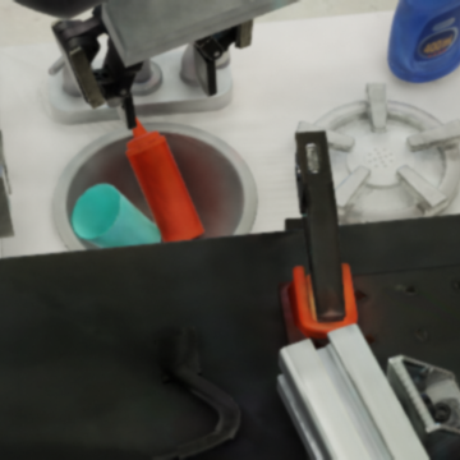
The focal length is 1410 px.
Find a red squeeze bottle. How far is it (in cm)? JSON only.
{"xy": [157, 182], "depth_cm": 115.2}
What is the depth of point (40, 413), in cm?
67.2
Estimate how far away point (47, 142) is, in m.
1.18
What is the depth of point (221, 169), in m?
1.17
